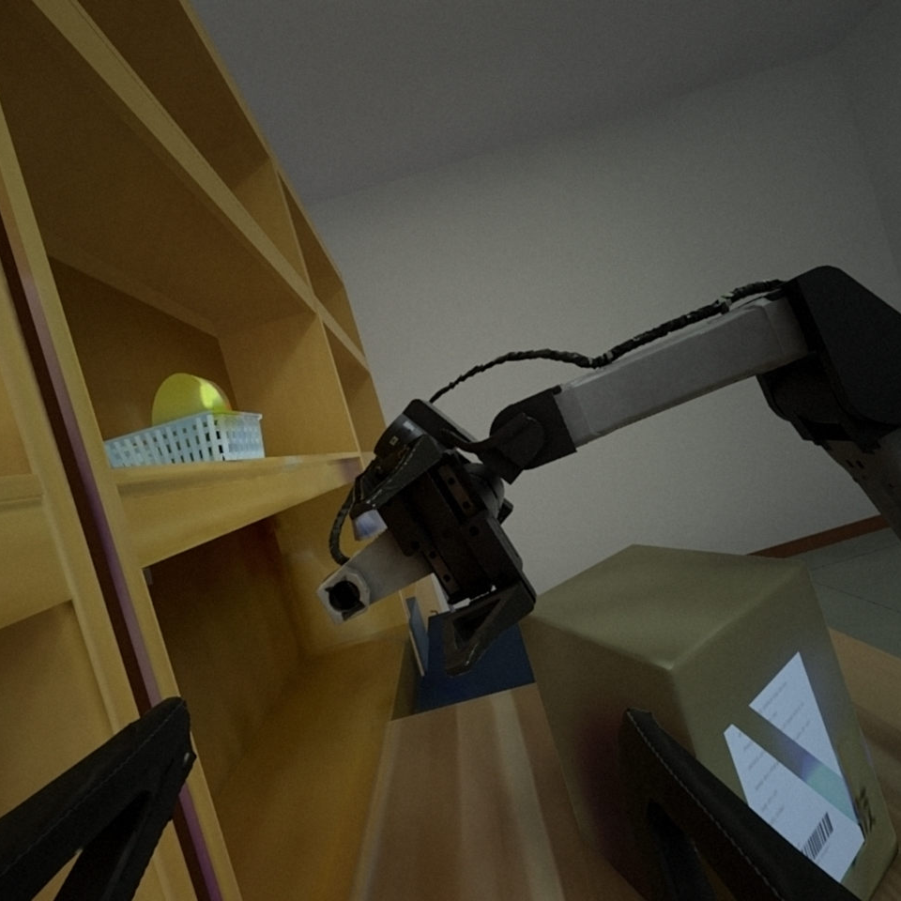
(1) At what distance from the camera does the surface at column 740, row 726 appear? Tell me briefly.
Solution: 27.0 cm or so.
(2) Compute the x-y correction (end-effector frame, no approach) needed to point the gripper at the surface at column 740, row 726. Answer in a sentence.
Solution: Slide 21.2 cm right and 18.3 cm down.
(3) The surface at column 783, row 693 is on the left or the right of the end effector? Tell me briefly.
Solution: Should be right.
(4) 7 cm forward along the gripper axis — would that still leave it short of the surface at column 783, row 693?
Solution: Yep.
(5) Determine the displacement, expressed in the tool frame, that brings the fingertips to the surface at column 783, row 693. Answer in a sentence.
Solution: It's 26.2 cm right, 18.2 cm down and 15.4 cm forward.
